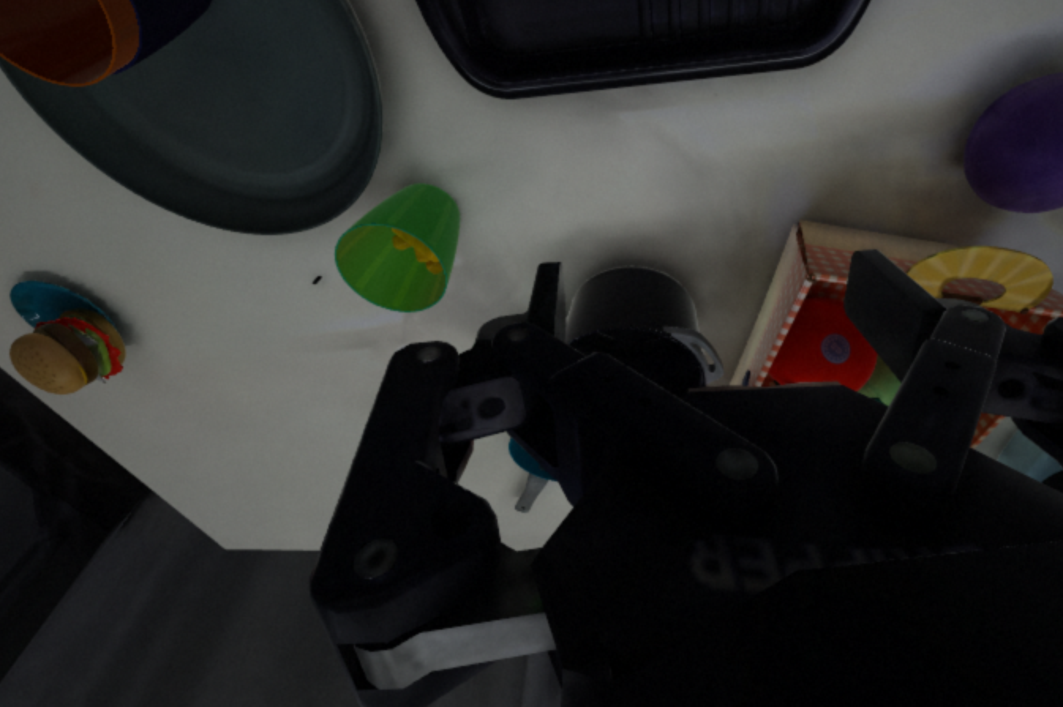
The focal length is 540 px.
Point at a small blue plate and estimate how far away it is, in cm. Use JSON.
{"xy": [46, 305], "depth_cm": 53.7}
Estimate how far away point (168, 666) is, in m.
1.218
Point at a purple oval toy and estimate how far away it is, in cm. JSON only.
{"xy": [1019, 168], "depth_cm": 31.2}
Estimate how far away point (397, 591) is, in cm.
6.8
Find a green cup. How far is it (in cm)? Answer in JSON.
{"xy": [439, 220], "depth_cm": 38.4}
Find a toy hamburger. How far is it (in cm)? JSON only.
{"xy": [49, 362], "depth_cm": 49.3}
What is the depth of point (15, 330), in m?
0.577
